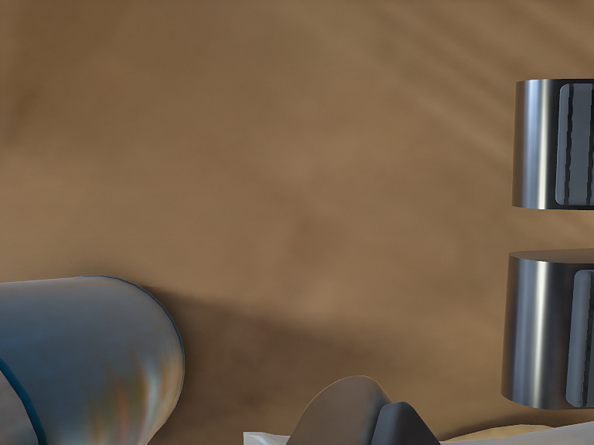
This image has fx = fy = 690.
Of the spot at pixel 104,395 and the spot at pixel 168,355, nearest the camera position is the spot at pixel 104,395.
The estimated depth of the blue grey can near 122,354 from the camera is five inches.
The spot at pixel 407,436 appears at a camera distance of three inches.
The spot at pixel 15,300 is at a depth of four inches.
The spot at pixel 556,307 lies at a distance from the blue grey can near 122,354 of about three inches.
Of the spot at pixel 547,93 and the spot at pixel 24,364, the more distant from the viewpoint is the spot at pixel 547,93.
